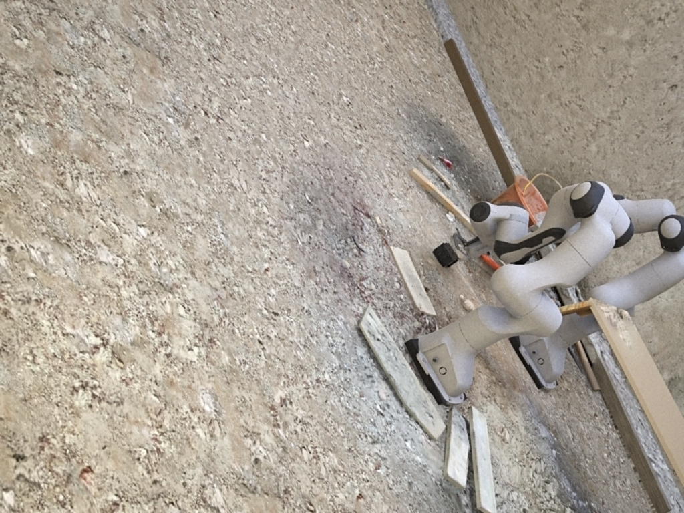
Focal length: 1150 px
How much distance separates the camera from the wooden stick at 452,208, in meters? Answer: 4.18
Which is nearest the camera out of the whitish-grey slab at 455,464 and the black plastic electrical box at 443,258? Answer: whitish-grey slab
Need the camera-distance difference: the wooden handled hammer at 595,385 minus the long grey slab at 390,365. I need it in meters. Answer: 1.31
